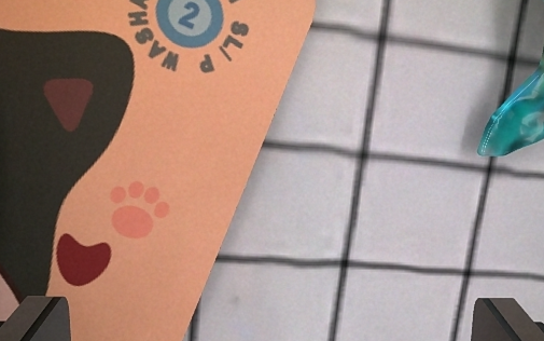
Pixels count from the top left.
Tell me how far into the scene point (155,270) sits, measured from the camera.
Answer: around 235 millimeters
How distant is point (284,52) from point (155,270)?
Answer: around 80 millimeters
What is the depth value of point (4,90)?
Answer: around 217 millimeters
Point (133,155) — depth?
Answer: around 227 millimeters
